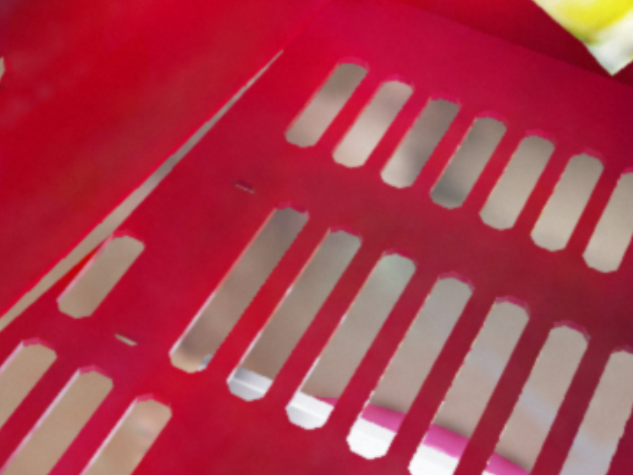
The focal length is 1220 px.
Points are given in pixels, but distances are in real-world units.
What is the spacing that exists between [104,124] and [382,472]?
9.6 cm

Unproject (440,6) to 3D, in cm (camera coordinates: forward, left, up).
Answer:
(29.4, -3.0, 5.6)

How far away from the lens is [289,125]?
27.0 cm

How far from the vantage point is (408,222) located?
254 mm

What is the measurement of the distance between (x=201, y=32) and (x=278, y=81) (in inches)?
0.81

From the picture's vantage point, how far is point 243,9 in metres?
0.285

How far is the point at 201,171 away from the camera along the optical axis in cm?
25.9

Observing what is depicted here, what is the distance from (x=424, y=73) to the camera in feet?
0.930

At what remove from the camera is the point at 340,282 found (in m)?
0.243

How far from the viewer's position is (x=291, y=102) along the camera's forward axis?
0.274m

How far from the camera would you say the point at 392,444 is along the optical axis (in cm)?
22.0

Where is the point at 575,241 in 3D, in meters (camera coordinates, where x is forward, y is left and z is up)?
(0.254, -0.054, -0.001)

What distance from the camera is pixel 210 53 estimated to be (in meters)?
0.277

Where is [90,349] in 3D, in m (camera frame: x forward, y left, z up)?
(0.229, 0.042, -0.021)
